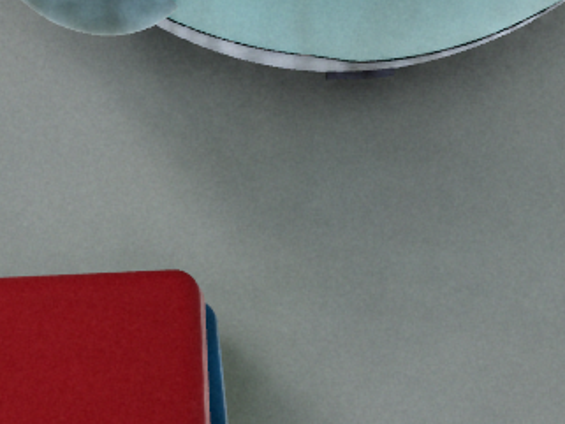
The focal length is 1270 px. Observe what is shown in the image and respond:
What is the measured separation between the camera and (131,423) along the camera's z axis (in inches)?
5.19

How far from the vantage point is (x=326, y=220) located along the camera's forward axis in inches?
8.46

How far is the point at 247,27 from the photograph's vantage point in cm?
17.2

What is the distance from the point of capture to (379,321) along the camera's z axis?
0.700ft

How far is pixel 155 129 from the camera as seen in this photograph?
0.215m

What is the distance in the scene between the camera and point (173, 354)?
133 millimetres

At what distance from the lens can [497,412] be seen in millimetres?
213

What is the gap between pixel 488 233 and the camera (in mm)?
216

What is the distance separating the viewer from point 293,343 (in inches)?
8.36
